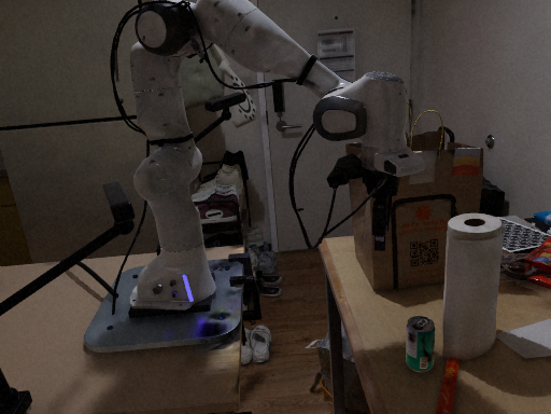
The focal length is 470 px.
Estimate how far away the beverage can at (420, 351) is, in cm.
96.5
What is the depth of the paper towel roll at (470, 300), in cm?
101.1
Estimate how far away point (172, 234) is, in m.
1.14
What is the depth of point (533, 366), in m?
0.98
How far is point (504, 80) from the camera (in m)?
2.08
